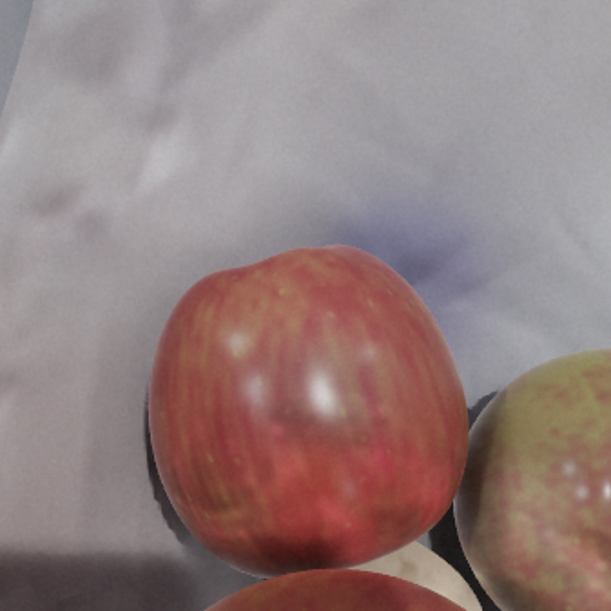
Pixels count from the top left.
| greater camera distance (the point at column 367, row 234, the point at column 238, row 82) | point at column 367, row 234 |
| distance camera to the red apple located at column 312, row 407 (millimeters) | 183 |
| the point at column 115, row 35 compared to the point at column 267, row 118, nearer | point at column 115, row 35 |
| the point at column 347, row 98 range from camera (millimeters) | 231 |
